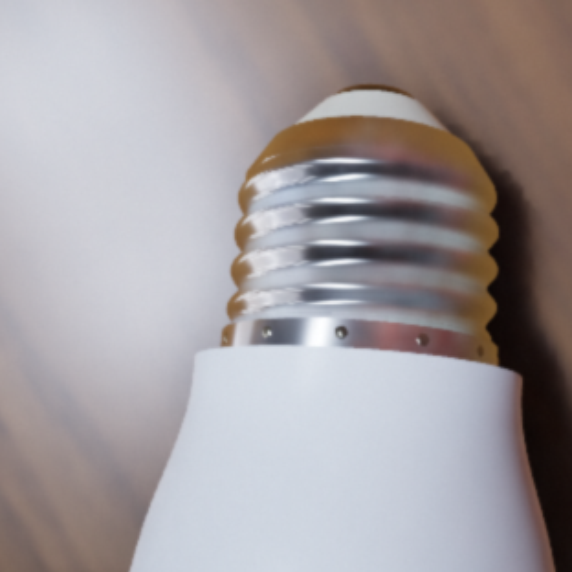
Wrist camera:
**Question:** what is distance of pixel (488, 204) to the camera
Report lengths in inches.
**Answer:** 3.0 in

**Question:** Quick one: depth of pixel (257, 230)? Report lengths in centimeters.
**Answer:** 7.4 cm

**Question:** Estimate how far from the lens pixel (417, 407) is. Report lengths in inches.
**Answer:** 2.4 in

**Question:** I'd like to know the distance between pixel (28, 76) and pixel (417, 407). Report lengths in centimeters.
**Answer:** 6.3 cm

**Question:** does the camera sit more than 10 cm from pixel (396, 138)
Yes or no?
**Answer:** No

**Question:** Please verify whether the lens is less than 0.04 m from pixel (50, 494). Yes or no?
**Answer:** No

